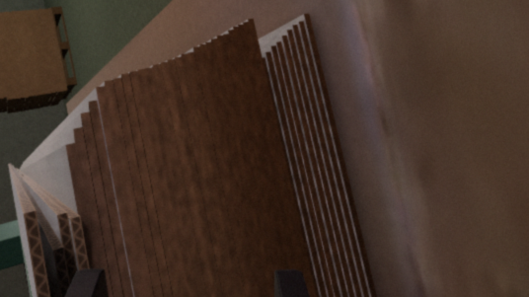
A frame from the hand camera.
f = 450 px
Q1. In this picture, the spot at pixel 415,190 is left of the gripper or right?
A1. right

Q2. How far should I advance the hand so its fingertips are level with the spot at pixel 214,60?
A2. 150 mm

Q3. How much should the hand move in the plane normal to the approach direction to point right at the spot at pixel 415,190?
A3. right by 129 mm, down by 38 mm

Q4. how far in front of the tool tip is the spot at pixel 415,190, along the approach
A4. 122 mm

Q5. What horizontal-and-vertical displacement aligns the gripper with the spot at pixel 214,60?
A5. right by 8 mm, up by 35 mm

